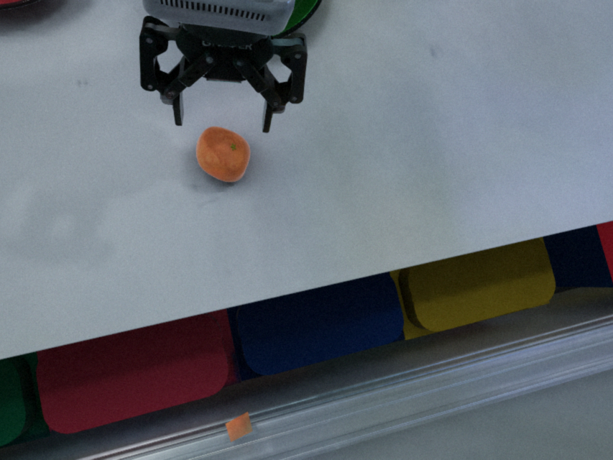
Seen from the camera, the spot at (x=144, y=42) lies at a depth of 35.5 cm.
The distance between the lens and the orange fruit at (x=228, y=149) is 46.5 cm.
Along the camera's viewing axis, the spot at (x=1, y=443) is 61.4 cm out.
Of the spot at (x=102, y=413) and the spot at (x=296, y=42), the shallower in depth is the spot at (x=296, y=42).
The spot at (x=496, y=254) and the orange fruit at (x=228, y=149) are 56.2 cm apart.
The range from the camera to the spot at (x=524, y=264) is 81.8 cm.
